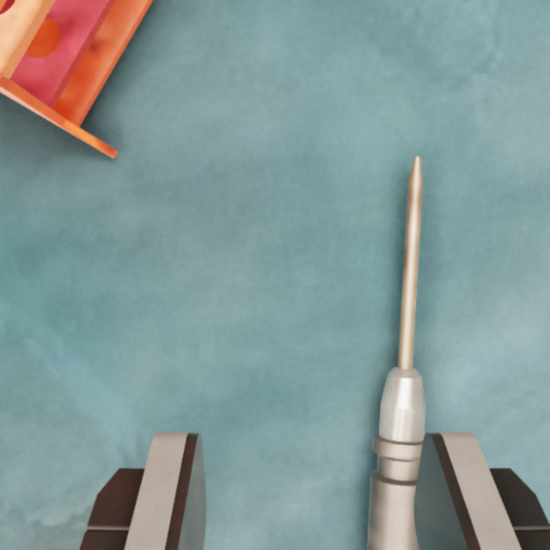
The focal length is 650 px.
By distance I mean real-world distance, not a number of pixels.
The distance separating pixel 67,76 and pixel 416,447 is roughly 131 mm.
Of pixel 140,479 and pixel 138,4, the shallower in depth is pixel 140,479.
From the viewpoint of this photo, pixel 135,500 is 92 mm away.
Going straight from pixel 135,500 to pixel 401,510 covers 101 mm.
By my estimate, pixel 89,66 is 184 mm from the camera.
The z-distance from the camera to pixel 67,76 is 163 mm.
